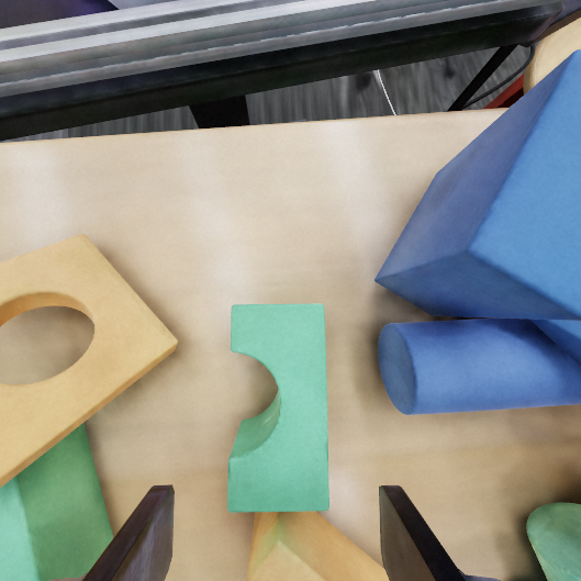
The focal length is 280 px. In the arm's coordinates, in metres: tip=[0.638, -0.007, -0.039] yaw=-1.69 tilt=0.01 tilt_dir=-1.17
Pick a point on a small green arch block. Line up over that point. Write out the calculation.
Small green arch block: pixel (266, 481)
Where the gripper would land: (277, 479)
Error right in the image ≈ -0.004 m
Error up in the image ≈ 0.000 m
Image right, in the arm's axes = (cos(yaw), sin(yaw)) = (cos(-1.69), sin(-1.69)) = (-0.119, -0.993)
Image up, in the arm's axes = (-sin(yaw), cos(yaw)) = (0.993, -0.119)
Move = error right × image right + error up × image up = -0.004 × (-0.119, -0.993) + 0.000 × (0.993, -0.119) = (0.000, 0.004) m
Goal = tip + move = (0.638, -0.007) + (0.000, 0.004) = (0.638, -0.003) m
Length of the move = √(0.000² + 0.004²) = 0.004 m
Already lined up (within 0.02 m)? 0.004 < 0.02, so yes
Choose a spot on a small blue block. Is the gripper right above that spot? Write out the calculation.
Small blue block: pixel (461, 368)
Where the gripper would land: (277, 479)
Error right in the image ≈ 0.071 m
Error up in the image ≈ 0.040 m
Image right, in the arm's axes = (cos(yaw), sin(yaw)) = (cos(-1.69), sin(-1.69)) = (-0.119, -0.993)
Image up, in the arm's axes = (-sin(yaw), cos(yaw)) = (0.993, -0.119)
Move = error right × image right + error up × image up = 0.071 × (-0.119, -0.993) + 0.040 × (0.993, -0.119) = (0.031, -0.075) m
Goal = tip + move = (0.638, -0.007) + (0.031, -0.075) = (0.669, -0.082) m
Length of the move = √(0.031² + (-0.075)²) = 0.081 m
Lined up (within 0.02 m)? 0.081 ≥ 0.02, so no
